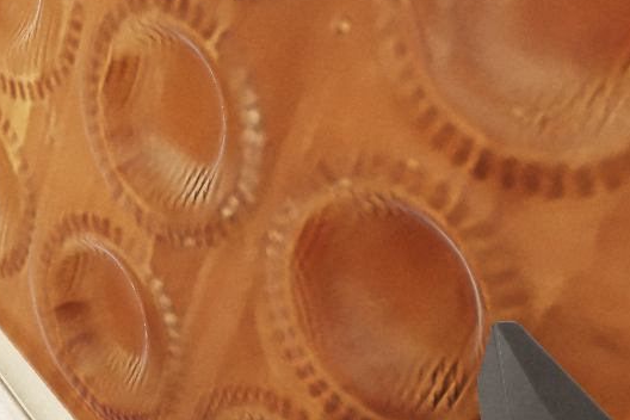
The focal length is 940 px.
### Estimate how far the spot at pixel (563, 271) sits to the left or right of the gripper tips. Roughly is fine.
right 2 in

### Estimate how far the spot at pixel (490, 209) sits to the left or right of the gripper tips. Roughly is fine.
right 2 in

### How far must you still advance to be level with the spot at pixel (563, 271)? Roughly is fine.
roughly 1 in

